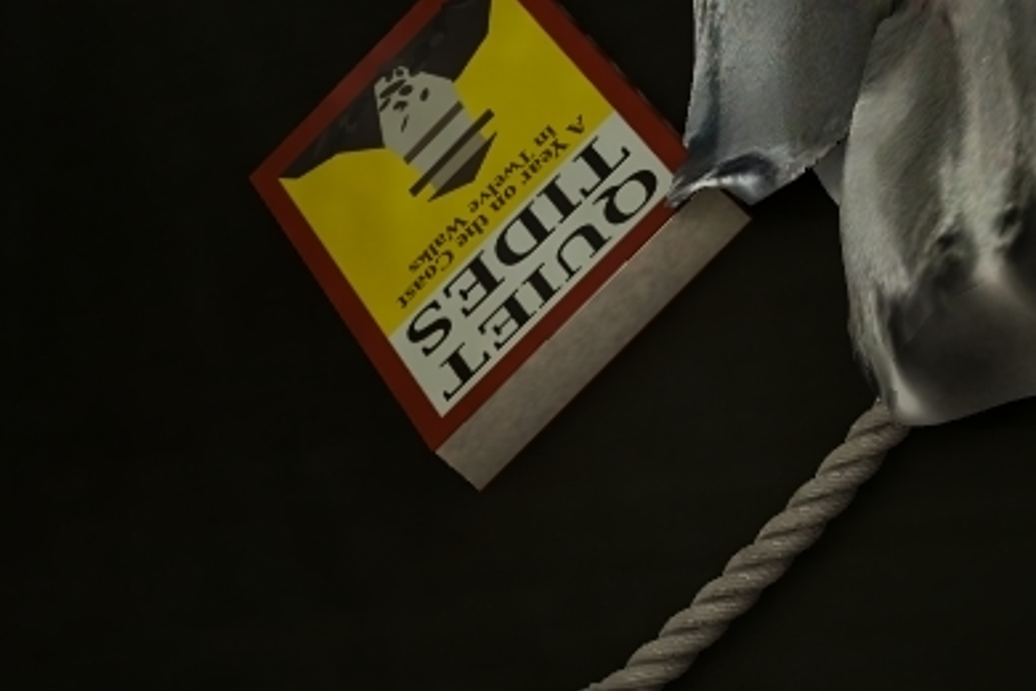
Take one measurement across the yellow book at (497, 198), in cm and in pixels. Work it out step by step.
Physical size ≈ 10.7 cm
Opposite edges: (357, 339), (623, 73)
Size in pixels = sqrt((623 - 357)^2 + (339 - 73)^2) = 376 px
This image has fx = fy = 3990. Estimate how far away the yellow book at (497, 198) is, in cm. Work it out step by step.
Depth = focal length * physical size / size in pixels = 3990 * 10.7 / 376 = 113.5 cm
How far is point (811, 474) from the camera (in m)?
1.002
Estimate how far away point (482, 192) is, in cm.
113.6
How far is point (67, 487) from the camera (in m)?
1.234
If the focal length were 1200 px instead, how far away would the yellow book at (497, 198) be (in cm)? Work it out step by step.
Depth = focal length * physical size / size in pixels = 1200 * 10.7 / 376 = 34.1 cm
